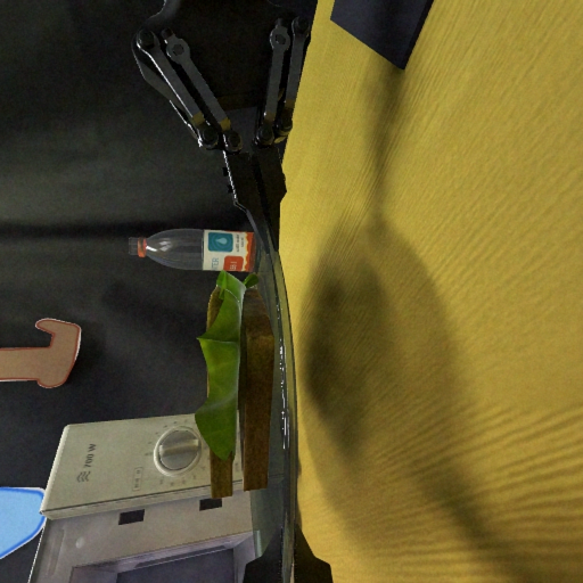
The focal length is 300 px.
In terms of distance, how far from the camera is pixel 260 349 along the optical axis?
179 millimetres

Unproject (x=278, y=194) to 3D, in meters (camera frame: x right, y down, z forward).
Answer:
(-0.008, -0.058, 0.181)

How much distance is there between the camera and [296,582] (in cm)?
10.2

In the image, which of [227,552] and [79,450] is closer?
[79,450]

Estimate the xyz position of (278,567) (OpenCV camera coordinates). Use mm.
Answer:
(-5, 98, 108)

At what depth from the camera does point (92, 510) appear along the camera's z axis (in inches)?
11.76

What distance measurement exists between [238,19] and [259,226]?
0.339 ft

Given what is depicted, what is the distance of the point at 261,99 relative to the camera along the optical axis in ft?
0.583

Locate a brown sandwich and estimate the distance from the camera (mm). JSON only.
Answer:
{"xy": [248, 331], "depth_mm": 182}

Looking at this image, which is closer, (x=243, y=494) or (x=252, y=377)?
(x=252, y=377)

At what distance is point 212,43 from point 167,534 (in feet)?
1.360

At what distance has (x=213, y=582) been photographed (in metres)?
0.478

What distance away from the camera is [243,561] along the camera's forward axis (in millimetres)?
429

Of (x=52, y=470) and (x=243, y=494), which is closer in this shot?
(x=52, y=470)

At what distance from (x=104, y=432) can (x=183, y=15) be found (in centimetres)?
37.0

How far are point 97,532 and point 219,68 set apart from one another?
41.0 cm

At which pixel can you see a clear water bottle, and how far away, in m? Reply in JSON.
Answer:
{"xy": [179, 240], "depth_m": 0.454}

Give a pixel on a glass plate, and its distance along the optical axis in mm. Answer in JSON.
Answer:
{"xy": [285, 475], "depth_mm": 112}

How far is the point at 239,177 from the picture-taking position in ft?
0.566

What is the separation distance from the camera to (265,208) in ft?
0.621
